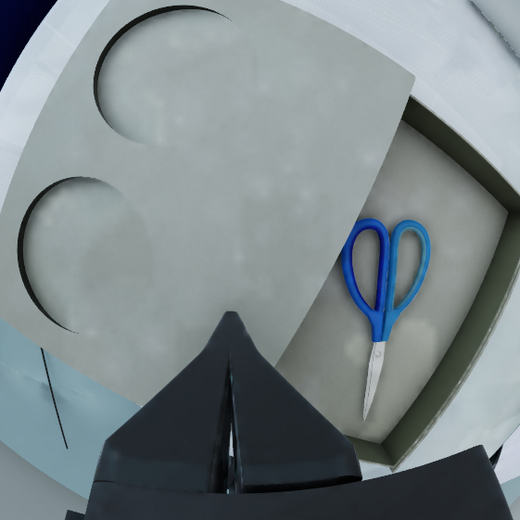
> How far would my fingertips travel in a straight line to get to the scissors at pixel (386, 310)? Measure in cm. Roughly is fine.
I'd put it at 13 centimetres.
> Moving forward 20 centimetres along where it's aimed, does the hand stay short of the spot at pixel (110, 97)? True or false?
false
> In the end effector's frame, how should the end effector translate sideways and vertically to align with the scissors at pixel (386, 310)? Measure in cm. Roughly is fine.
To center the scissors at pixel (386, 310) on the tool axis, the gripper moves 10 centimetres to the right and 4 centimetres down.
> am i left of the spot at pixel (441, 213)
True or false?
true
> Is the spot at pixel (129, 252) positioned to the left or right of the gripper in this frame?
My answer: left.
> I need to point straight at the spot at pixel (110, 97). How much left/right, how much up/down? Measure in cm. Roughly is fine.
The move is 6 centimetres to the left and 8 centimetres up.
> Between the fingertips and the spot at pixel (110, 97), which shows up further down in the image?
The fingertips are further down in the image.
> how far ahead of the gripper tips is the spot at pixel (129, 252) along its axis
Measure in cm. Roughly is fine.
Close to 4 centimetres.
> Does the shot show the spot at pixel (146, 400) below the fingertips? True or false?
True.
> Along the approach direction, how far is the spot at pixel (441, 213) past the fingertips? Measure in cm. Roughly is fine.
Estimated 8 centimetres.
